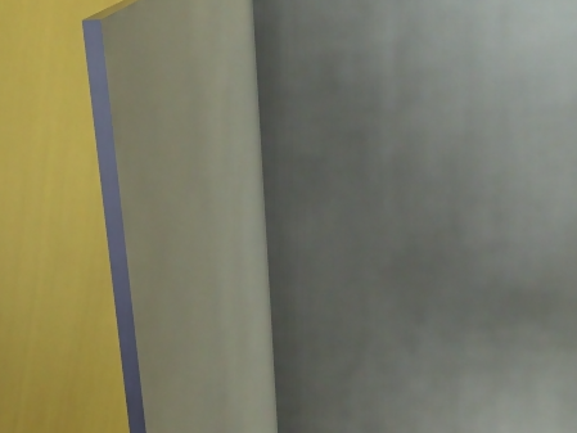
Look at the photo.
Input: How much distance separates the camera from point (314,428)? Round it. Say it as you would aloud.
Output: twenty-seven centimetres
Input: Estimate how far from the lens point (405,379) is. Round it. Say it as you would aloud.
Output: twenty-seven centimetres
Input: the depth at point (405,43)? Round it. Say it as you would aloud.
Output: twenty-four centimetres
Input: I need to know which of point (179,8) and point (468,300) is farther from the camera.
Output: point (468,300)
Input: what depth is point (455,269) at
Round it. Say it as you would aloud.
Output: twenty-six centimetres
Input: Is point (468,111) at less than 40 centimetres from the camera? (yes/no)
Output: yes
Input: What's the length of the vector from point (314,428) to point (405,43)? Round it. Say it as you would aloud.
Output: eleven centimetres
